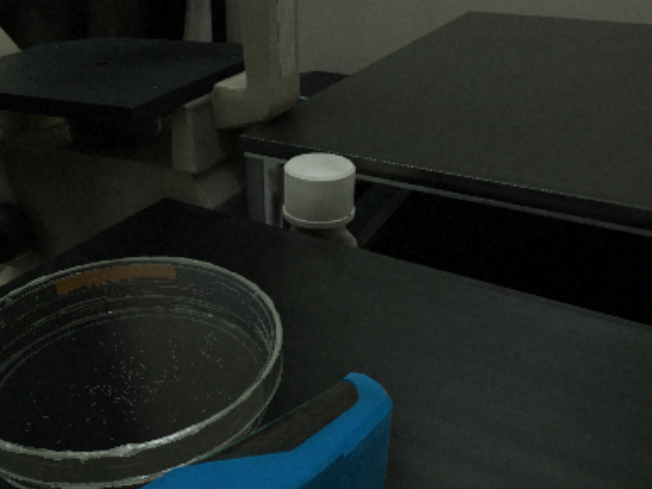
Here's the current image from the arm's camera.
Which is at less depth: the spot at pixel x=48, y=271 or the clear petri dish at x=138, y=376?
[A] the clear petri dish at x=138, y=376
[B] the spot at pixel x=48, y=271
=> [A]
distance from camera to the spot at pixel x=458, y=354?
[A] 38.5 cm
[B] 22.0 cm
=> [B]
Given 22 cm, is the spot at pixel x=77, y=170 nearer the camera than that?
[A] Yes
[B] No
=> [B]
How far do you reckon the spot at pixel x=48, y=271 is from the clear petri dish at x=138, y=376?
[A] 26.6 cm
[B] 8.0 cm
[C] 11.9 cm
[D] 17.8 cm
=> [C]
